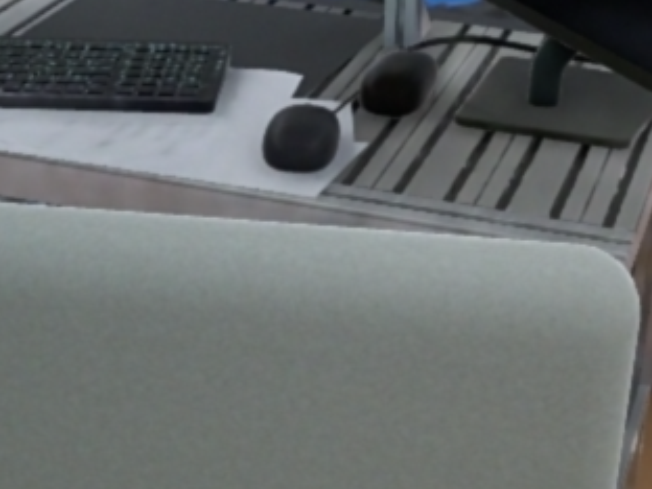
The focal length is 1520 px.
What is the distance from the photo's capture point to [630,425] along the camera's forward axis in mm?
1868

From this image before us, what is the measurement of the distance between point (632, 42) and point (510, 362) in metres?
0.637

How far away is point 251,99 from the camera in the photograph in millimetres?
1303

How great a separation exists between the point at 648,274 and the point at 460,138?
72.3 cm

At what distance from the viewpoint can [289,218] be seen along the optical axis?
114.5 cm

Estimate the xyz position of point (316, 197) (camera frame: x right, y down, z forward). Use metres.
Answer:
(-0.007, -0.035, 1.140)

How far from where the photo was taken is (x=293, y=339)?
0.575 meters

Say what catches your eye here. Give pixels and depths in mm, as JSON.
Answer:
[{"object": "computer mouse", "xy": [387, 86], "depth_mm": 1268}, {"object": "black keyboard", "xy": [155, 70], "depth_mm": 1309}]

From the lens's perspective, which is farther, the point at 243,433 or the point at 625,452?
the point at 625,452

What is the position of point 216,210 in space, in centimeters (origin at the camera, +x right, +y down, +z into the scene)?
(-8.4, -2.6, 116.3)

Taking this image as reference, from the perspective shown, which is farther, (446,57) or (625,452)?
(625,452)

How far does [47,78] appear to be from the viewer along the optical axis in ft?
4.241

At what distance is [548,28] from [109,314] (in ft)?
2.453

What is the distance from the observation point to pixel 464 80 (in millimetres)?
1357

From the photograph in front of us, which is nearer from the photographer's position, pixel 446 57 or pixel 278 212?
pixel 278 212

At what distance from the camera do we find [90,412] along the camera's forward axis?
23.71 inches

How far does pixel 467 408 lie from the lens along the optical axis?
580 mm

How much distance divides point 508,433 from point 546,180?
0.612 metres
